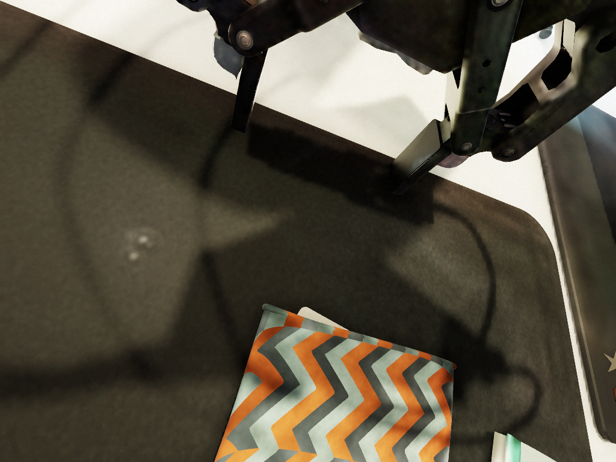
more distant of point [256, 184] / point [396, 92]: Point [396, 92].
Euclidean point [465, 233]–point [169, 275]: 17.9 cm.
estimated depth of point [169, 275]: 11.5 cm.
